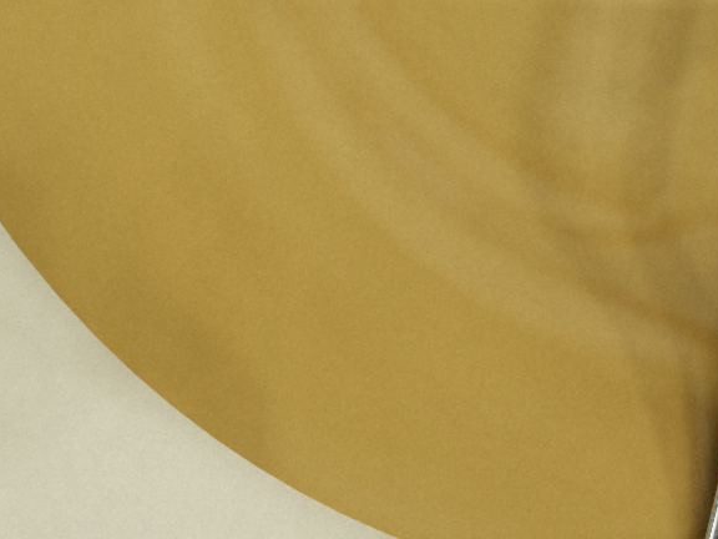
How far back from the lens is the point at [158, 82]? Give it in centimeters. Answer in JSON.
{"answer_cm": 12.9}
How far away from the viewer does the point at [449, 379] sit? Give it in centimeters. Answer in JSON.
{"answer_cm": 14.7}
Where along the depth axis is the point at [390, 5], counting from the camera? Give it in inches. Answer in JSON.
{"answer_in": 5.6}
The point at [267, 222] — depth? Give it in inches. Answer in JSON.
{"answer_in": 5.4}
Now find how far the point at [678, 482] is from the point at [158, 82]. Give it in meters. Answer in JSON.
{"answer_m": 0.092}
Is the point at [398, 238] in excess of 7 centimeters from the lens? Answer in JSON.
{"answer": true}
